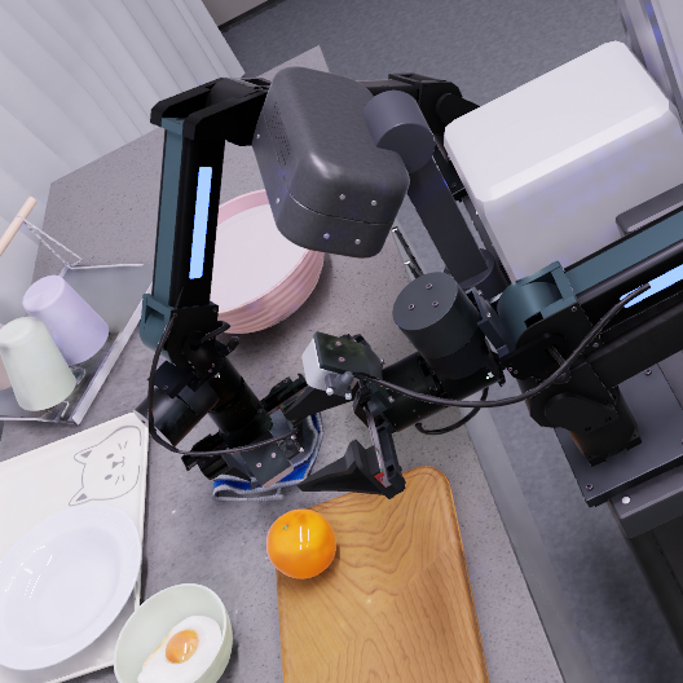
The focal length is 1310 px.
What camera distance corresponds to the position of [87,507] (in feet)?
5.429

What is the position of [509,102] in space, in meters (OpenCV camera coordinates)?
(0.174, -0.247, 1.349)

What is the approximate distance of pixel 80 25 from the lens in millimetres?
2703

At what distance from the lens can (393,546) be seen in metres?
1.438

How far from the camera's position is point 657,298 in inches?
43.52

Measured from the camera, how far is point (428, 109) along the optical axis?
1.517 meters

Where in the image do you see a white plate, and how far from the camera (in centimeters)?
(49, 586), 163.6 centimeters

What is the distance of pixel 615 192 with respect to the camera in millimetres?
1286

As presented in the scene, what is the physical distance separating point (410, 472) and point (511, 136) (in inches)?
16.18

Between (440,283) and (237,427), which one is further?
(237,427)

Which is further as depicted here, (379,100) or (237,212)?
(237,212)

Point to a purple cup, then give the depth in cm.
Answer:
[79,320], 182.9 cm

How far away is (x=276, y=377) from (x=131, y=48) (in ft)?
4.957

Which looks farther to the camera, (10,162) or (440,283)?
(10,162)

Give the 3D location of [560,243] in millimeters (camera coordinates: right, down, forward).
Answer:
(221, -99, 1315)

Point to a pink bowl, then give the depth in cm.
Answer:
(305, 281), 172.9 cm

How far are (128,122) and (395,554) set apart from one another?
5.242 ft

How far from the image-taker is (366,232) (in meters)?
1.240

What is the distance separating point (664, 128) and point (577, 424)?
1.004 ft

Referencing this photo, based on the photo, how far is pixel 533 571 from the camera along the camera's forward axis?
1797 mm

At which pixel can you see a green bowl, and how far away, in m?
(139,638), 1.481 m
